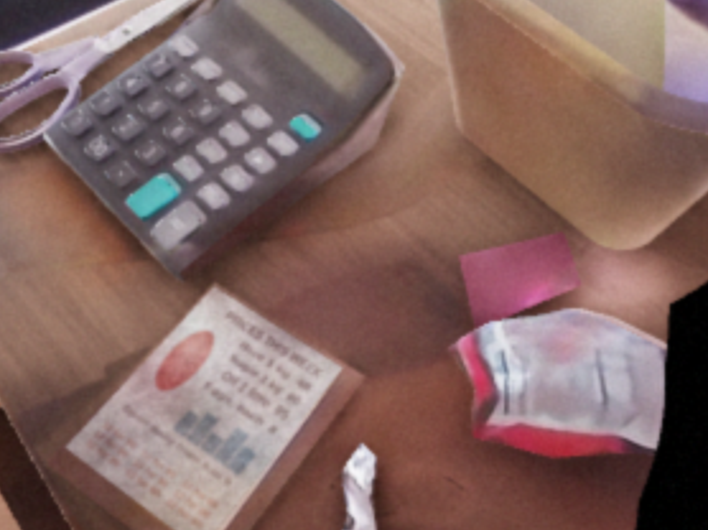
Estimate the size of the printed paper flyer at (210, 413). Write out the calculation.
Real size ≈ 10.3 cm
Opposite edges: (127, 524), (279, 323)
Size in pixels = √((279 - 127)² + (524 - 323)²) = 252 px
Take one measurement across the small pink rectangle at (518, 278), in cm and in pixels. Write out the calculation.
Real size ≈ 5.4 cm
Opposite edges: (466, 292), (574, 265)
Size in pixels = √((574 - 466)² + (292 - 265)²) = 111 px
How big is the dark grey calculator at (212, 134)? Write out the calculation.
Real size ≈ 15.2 cm
Opposite edges: (117, 217), (351, 15)
Size in pixels = √((351 - 117)² + (217 - 15)²) = 309 px
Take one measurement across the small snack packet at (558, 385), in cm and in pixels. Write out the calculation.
Real size ≈ 5.5 cm
Opposite edges: (556, 311), (560, 455)
Size in pixels = √((560 - 556)² + (455 - 311)²) = 144 px
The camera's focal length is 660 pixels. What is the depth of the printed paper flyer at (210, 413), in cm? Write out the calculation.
Depth = focal length · real size / size in pixels = 660 · 10.3 / 252 = 27.0 cm
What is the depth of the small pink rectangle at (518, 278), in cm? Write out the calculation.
Depth = focal length · real size / size in pixels = 660 · 5.4 / 111 = 32.1 cm
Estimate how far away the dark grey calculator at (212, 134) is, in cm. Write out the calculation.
Depth = focal length · real size / size in pixels = 660 · 15.2 / 309 = 32.5 cm
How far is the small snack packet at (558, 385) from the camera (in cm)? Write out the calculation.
Depth = focal length · real size / size in pixels = 660 · 5.5 / 144 = 25.2 cm
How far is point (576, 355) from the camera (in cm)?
24.6
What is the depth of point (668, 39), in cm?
25.7
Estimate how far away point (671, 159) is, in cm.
23.5
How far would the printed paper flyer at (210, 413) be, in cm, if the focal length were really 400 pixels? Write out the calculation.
Depth = focal length · real size / size in pixels = 400 · 10.3 / 252 = 16.3 cm
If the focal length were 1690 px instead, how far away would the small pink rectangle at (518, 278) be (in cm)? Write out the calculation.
Depth = focal length · real size / size in pixels = 1690 · 5.4 / 111 = 82.2 cm
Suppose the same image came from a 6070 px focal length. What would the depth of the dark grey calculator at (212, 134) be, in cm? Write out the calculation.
Depth = focal length · real size / size in pixels = 6070 · 15.2 / 309 = 298.6 cm
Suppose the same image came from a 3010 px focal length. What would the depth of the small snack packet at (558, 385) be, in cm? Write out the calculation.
Depth = focal length · real size / size in pixels = 3010 · 5.5 / 144 = 115.0 cm
